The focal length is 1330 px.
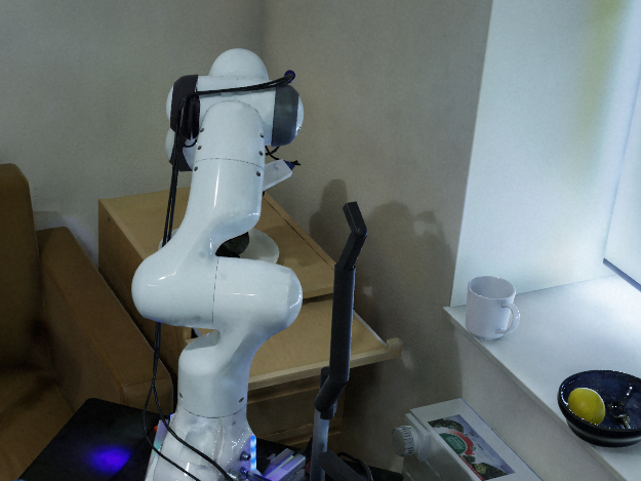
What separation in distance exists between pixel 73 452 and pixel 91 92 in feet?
3.88

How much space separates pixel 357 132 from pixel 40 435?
0.95 meters

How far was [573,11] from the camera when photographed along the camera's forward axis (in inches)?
99.22

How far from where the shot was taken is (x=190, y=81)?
211.6cm

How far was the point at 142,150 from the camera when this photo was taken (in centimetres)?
333.7

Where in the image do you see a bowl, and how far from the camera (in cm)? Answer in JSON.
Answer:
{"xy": [615, 386], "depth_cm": 243.0}

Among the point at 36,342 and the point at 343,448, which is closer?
the point at 36,342

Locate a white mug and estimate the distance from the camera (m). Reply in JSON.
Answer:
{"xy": [489, 319], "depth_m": 2.586}

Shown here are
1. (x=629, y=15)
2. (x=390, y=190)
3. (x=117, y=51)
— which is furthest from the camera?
(x=117, y=51)

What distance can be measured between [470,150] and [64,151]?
44.62 inches

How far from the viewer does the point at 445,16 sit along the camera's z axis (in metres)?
2.57

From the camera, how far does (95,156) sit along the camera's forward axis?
3.29m

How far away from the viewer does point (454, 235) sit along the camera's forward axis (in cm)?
266.4

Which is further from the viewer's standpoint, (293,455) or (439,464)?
(439,464)

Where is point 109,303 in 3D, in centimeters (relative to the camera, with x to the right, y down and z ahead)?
(-44.4, 13.2, 279.3)

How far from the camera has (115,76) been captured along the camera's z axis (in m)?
3.21

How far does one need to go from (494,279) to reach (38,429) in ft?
3.27

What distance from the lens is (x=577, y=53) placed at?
2.57 metres

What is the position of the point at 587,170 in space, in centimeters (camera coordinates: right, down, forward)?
(54.1, -14.2, 272.5)
